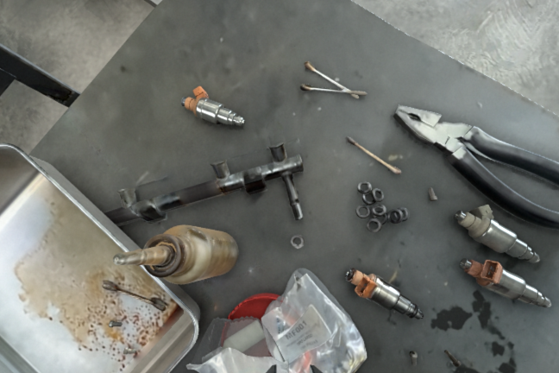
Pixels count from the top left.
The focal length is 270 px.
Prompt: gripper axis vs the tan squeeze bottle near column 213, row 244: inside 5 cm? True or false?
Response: False.

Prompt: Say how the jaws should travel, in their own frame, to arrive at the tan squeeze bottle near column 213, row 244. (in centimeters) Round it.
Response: Left: 6 cm / up: 7 cm / forward: 7 cm.

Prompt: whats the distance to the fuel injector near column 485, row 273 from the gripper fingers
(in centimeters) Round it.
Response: Roughly 20 cm.

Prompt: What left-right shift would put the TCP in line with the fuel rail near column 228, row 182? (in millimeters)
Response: Left: 62 mm.

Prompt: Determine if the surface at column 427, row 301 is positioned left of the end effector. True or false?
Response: False.

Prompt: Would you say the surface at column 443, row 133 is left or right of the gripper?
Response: Right.

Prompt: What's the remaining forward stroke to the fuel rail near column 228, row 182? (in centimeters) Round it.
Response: Roughly 12 cm.

